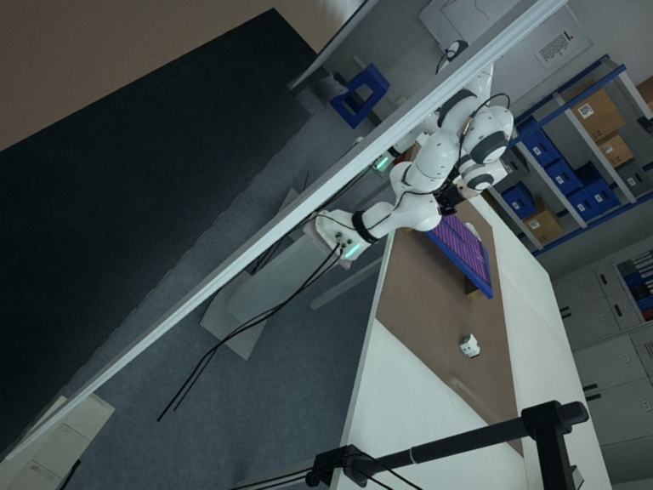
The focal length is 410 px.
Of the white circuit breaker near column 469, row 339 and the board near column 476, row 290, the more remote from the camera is the board.
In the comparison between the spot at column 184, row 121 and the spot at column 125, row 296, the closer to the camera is the spot at column 125, row 296.
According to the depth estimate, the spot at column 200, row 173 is 218 cm from the camera.
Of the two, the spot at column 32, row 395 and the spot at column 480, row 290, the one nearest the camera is the spot at column 32, row 395.
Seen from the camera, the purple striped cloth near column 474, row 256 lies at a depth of 190 cm.
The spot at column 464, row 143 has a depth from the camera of 111 cm.
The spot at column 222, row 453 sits 151 cm from the camera.
